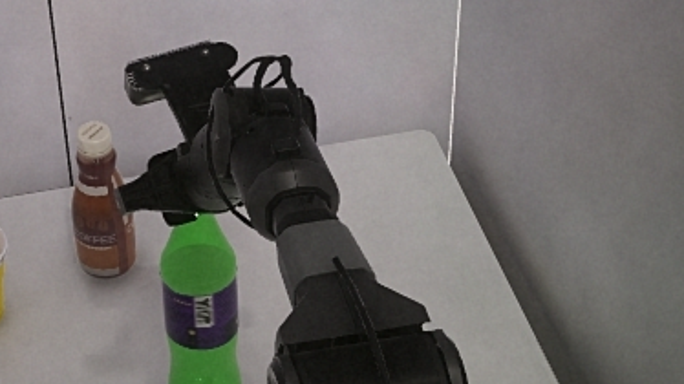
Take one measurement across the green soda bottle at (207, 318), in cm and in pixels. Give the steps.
Actual span ≈ 6.1 cm
Opposite edges: (164, 321), (239, 316)
Span in pixels = √((239 − 164)² + (321 − 316)²) = 75 px
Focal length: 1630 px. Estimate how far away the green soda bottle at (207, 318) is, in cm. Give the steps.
Distance from the camera = focal length × actual span / span in pixels = 1630 × 6.1 / 75 = 132.6 cm
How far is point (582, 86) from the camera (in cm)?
136.2
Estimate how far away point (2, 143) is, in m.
1.632
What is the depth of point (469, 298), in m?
1.510
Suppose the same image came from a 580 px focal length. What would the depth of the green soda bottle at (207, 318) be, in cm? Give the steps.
Distance from the camera = focal length × actual span / span in pixels = 580 × 6.1 / 75 = 47.2 cm
